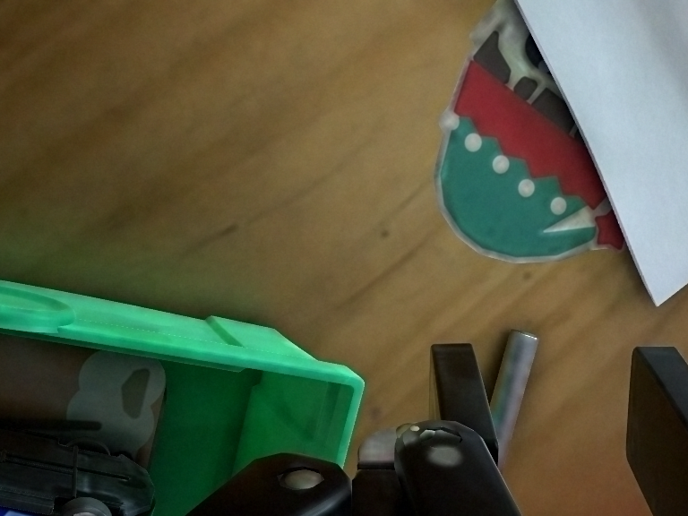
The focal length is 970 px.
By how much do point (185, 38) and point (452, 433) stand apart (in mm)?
145

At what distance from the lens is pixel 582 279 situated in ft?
0.902

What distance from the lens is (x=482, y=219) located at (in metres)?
0.264

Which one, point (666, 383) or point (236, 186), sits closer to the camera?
point (666, 383)

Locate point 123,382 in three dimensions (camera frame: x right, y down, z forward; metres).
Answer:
(-0.049, 0.028, 0.214)

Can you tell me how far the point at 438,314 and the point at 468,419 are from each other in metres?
0.129

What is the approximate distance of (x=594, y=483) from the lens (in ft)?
0.935

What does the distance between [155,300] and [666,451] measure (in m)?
0.138

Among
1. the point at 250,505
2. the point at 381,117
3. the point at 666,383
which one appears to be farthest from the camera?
the point at 381,117

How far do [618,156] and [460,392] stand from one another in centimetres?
14.5

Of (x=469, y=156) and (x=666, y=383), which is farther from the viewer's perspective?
(x=469, y=156)

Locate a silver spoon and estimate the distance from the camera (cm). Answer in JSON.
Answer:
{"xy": [503, 391], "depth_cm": 26.5}

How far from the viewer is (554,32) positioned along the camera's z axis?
257 millimetres

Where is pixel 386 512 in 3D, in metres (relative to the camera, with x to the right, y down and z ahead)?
(0.005, 0.031, 0.119)

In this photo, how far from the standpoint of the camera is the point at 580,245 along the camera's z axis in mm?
273

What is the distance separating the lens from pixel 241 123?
24.3 centimetres

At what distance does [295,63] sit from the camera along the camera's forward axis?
0.244 meters

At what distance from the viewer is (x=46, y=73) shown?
22.9cm
